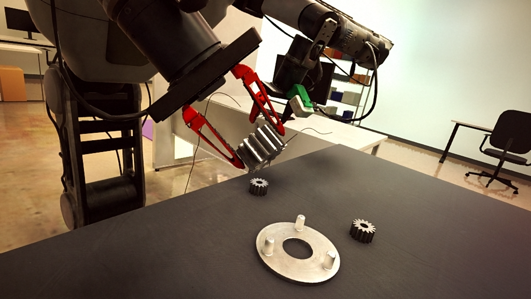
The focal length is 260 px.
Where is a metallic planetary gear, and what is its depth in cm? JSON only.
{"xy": [255, 159], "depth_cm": 23.6}
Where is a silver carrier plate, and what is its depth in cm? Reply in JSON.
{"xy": [319, 274], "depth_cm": 38.0}
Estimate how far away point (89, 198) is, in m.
0.666
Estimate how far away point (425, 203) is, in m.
0.695
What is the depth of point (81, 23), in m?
0.421
